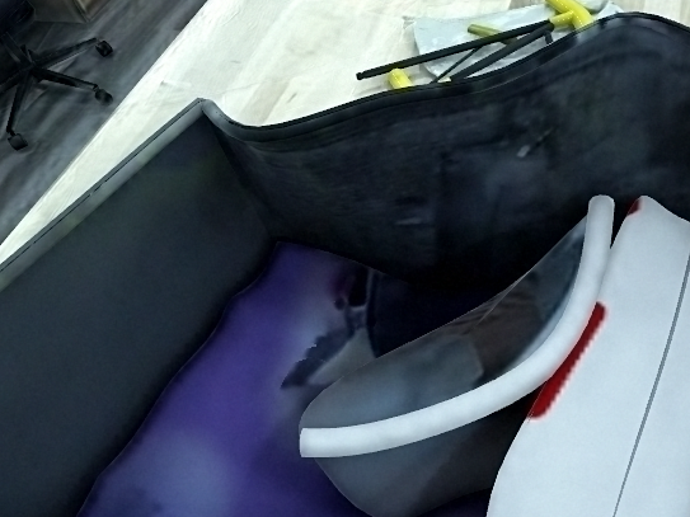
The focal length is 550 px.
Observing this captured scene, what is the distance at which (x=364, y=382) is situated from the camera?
0.754 feet

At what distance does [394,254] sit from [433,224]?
37 millimetres

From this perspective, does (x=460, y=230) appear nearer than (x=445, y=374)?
No

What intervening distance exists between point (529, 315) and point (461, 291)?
96 mm

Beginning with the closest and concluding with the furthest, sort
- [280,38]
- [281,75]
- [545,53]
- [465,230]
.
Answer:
[545,53] < [465,230] < [281,75] < [280,38]

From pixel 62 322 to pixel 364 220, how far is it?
151 millimetres

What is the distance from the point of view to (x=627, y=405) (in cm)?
19.0

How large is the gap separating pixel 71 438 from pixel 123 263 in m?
0.077

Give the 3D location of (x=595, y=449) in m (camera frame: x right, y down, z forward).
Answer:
(0.086, 0.066, 0.184)

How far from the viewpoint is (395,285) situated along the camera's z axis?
1.053ft

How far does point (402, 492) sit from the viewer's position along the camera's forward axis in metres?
0.232

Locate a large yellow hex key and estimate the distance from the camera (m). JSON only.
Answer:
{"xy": [567, 17], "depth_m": 0.673}

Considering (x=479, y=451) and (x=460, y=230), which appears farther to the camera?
(x=460, y=230)

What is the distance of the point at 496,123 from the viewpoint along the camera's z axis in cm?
23.4

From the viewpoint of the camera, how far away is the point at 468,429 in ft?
0.717

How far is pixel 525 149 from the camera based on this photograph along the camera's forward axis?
0.822 feet

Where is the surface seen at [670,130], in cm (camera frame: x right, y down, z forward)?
(14.2, -5.6, 23.4)

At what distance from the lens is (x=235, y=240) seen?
0.292m
